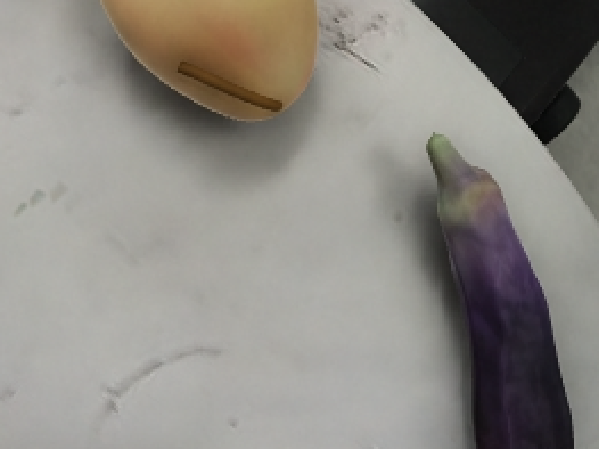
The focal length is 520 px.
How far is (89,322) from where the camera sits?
191 mm

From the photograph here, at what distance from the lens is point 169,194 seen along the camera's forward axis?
7.69 inches

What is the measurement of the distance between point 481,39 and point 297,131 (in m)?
0.464

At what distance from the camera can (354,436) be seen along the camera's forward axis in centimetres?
19.9

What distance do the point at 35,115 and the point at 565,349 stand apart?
0.817 ft

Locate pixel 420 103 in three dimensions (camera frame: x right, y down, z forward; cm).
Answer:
(5.0, -4.8, 20.5)

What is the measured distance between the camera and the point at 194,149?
197 mm

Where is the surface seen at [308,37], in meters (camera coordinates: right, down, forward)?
(0.006, -0.061, 0.165)

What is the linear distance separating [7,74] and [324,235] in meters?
0.150

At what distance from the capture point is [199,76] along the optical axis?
0.152 m

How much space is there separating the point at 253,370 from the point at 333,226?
6.3 cm

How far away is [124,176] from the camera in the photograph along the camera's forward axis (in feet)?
0.637

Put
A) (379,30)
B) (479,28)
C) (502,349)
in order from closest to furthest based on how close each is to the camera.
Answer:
(502,349) → (379,30) → (479,28)

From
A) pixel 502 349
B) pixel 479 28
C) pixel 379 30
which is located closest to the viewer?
pixel 502 349

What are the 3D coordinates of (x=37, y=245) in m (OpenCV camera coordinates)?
(-0.105, 0.007, 0.190)

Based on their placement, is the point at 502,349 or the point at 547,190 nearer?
the point at 502,349

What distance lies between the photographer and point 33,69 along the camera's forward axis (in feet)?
0.630

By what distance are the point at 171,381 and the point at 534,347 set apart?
14.2cm

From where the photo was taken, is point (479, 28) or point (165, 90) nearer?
point (165, 90)

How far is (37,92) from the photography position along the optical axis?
0.192 m

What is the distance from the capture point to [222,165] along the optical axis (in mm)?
197

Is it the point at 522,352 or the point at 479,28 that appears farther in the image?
the point at 479,28

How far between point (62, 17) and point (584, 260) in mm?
248
